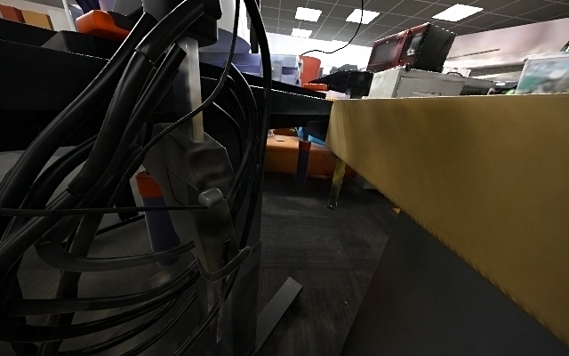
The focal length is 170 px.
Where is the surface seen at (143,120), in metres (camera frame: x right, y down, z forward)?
(-0.054, -0.022, 0.068)

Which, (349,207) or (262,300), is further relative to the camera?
(349,207)

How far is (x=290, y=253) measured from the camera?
96.1cm

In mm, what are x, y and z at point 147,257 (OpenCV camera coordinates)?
(-61, 35, 78)

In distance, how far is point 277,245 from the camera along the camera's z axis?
3.300ft

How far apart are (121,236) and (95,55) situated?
1.23 m

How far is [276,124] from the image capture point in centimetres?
24.8

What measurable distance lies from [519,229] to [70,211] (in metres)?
0.11

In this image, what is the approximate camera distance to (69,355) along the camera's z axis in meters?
0.10

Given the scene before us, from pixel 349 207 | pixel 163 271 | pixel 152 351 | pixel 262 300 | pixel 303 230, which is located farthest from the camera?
pixel 349 207

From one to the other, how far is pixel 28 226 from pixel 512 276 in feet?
0.37

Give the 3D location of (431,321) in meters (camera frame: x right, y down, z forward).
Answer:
(0.061, 0.060, 0.073)

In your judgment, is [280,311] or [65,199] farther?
[280,311]

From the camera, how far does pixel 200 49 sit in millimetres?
313

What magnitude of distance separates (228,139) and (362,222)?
1.31 metres

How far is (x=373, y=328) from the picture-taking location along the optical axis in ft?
0.36

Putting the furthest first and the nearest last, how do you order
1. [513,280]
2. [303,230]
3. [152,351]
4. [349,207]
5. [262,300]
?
[349,207], [303,230], [262,300], [152,351], [513,280]

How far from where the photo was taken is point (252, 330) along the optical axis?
0.46 meters

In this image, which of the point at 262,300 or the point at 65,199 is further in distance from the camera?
the point at 262,300

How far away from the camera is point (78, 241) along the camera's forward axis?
2.63 inches

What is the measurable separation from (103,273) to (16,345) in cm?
100.5

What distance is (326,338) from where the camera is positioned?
62.2 centimetres

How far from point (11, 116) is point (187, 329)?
0.79 metres
